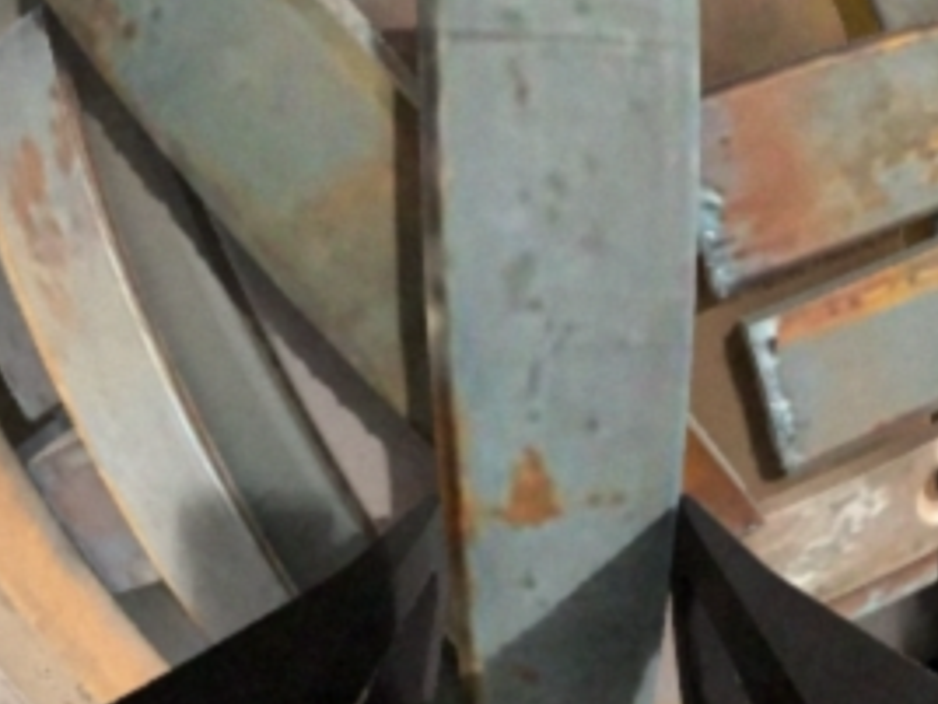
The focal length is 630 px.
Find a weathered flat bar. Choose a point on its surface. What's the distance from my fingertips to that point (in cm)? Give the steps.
Where the fingertips would meet: pixel (559, 519), depth ≈ 11.4 cm
Weathered flat bar: pixel (579, 50), depth ≈ 8.6 cm
Forward = object depth − fingertip depth = 8.6 − 11.4 = -2.8 cm
Right of the fingertips ≈ 0.2 cm
Down from the fingertips ≈ -7.6 cm
Total distance = √(forward² + right² + down²) = √((-2.8)² + 0.2² + (-7.6)²) = 8.1 cm
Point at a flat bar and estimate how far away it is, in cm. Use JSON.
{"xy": [197, 502], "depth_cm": 14.7}
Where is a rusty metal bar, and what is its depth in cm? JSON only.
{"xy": [782, 204], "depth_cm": 12.2}
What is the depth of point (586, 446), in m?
0.10
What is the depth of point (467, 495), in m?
0.11
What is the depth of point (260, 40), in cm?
9.8
